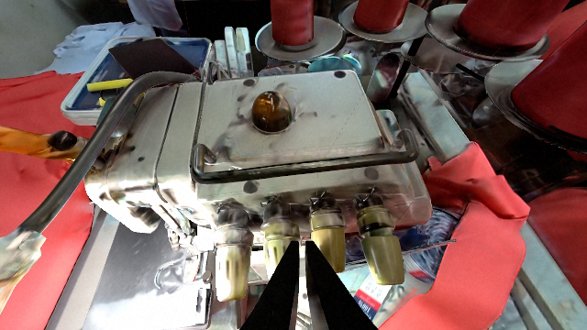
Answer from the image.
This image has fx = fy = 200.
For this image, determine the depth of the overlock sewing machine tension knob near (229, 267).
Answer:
10.3 cm
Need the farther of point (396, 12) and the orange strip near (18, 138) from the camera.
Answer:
point (396, 12)
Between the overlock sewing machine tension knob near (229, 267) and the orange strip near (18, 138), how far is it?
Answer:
11.5 cm
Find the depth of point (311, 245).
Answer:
9.4 cm
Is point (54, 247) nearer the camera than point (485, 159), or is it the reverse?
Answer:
point (54, 247)
